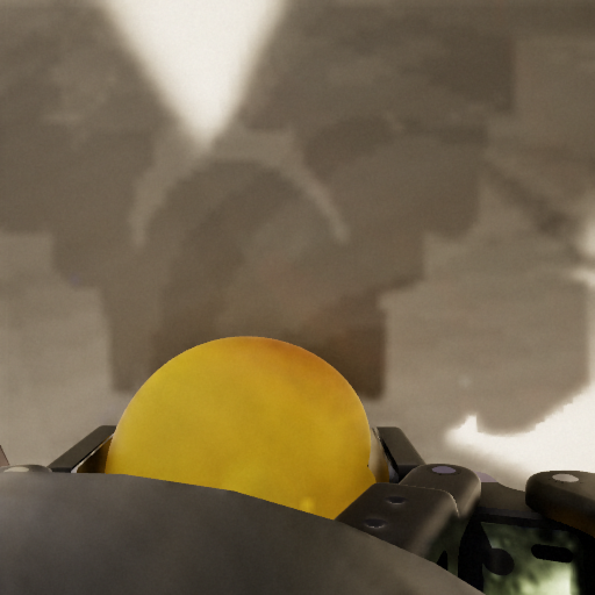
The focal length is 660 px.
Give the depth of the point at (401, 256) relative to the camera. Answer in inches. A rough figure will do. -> approx. 7 in
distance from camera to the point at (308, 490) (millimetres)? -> approx. 124 mm
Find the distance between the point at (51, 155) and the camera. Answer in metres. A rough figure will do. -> approx. 0.18 m
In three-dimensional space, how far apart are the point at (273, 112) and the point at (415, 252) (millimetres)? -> approx. 53 mm
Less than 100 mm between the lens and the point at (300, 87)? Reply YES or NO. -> NO
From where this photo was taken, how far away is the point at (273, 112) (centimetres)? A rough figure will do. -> approx. 18 cm
